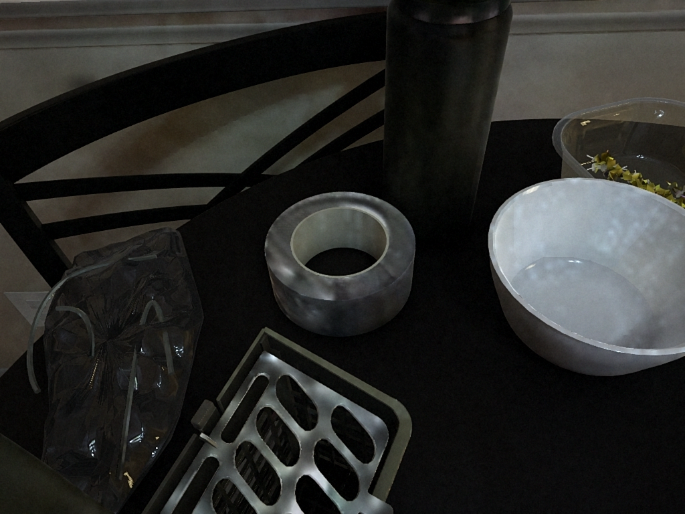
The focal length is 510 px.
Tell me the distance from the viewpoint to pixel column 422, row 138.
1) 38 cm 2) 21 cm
1)
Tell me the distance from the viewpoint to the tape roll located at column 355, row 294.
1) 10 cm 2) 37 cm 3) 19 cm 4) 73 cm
2)
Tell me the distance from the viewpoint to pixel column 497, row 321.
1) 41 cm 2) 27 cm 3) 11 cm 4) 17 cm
1)
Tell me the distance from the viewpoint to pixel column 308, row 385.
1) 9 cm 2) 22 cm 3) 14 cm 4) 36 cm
2)
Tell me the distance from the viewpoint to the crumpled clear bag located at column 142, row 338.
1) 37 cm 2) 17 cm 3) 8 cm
1)
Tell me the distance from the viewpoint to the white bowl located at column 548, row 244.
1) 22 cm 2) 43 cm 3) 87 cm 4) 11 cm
2)
